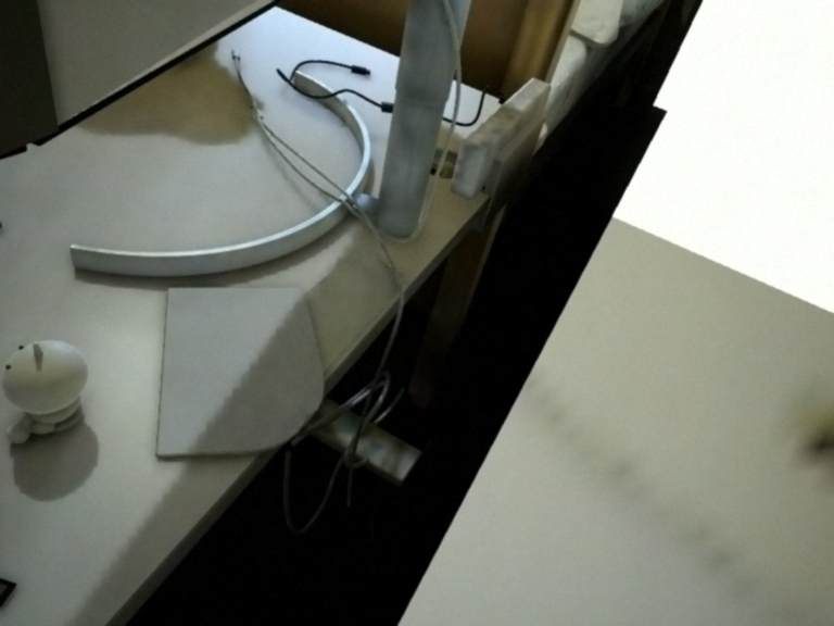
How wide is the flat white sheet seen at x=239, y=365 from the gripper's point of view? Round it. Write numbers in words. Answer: Five inches.
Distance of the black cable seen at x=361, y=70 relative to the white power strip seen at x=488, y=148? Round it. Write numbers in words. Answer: Twelve inches.
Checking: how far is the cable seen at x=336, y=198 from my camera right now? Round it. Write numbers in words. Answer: Twenty-five inches.
